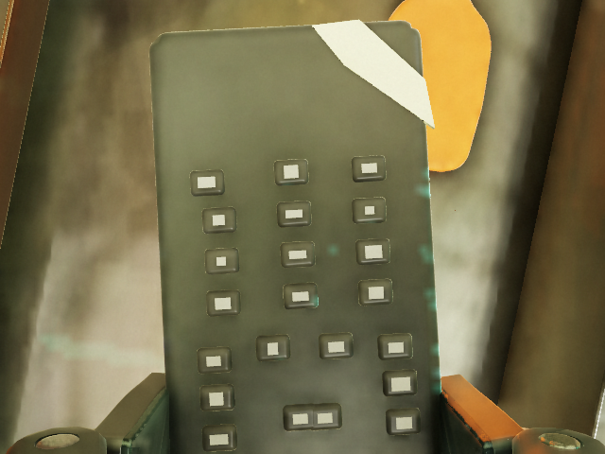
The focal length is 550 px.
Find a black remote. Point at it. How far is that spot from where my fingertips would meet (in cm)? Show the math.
Where the fingertips would meet: pixel (306, 418), depth ≈ 11.7 cm
Black remote: pixel (317, 275), depth ≈ 10.0 cm
Ahead = object depth − fingertip depth = 10.0 − 11.7 = -1.7 cm
Right of the fingertips ≈ 0.2 cm
Down from the fingertips ≈ -3.2 cm
Total distance = √(ahead² + right² + down²) = √((-1.7)² + 0.2² + (-3.2)²) = 3.6 cm
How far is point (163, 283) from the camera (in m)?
0.10
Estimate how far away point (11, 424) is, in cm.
28.0
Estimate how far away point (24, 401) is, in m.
0.28
